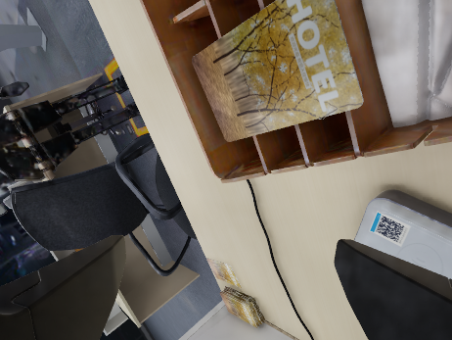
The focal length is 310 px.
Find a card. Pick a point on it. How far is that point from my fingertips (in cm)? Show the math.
Where the fingertips would meet: at (229, 251), depth ≈ 11.1 cm
Card: at (238, 79), depth ≈ 16.6 cm
Forward = object depth − fingertip depth = 16.6 − 11.1 = 5.5 cm
Right of the fingertips ≈ 1.0 cm
Down from the fingertips ≈ -8.2 cm
Total distance = √(forward² + right² + down²) = √(5.5² + 1.0² + (-8.2)²) = 9.9 cm
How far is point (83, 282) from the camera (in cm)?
7.8
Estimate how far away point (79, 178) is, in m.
1.002
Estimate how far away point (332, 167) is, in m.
0.294
